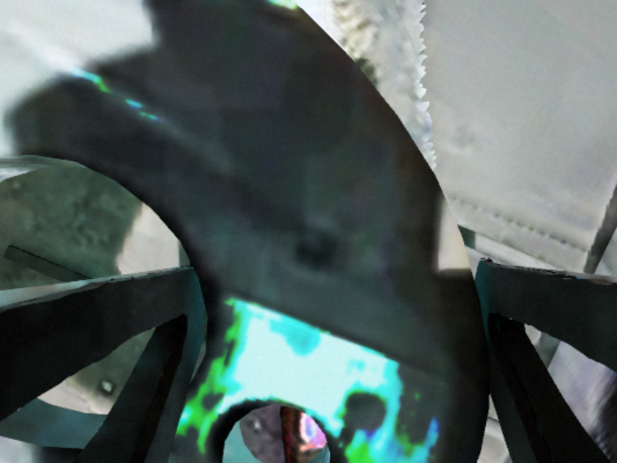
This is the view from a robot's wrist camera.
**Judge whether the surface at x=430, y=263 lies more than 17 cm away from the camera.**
No

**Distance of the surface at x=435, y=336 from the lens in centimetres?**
8.0 cm

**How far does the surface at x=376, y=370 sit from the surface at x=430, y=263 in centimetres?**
2.5 cm

